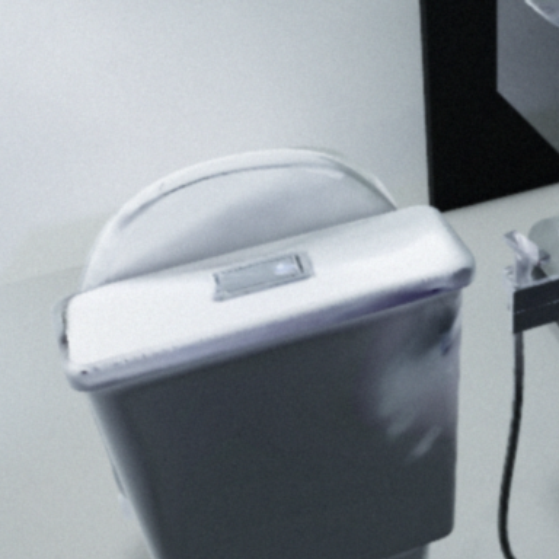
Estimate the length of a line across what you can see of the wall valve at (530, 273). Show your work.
True span ≈ 8.9 cm
Edge pixels: (524, 235), (539, 325)
Span in pixels = √((539 − 524)² + (325 − 235)²) = 91 px
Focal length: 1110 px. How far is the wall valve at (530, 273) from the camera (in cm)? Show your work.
Distance = focal length × true span / span in pixels = 1110 × 8.9 / 91 = 108.6 cm
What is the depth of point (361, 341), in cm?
101.9
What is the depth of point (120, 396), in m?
0.950
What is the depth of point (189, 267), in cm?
102.1
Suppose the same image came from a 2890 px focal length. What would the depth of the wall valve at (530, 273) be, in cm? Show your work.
Distance = focal length × true span / span in pixels = 2890 × 8.9 / 91 = 282.6 cm
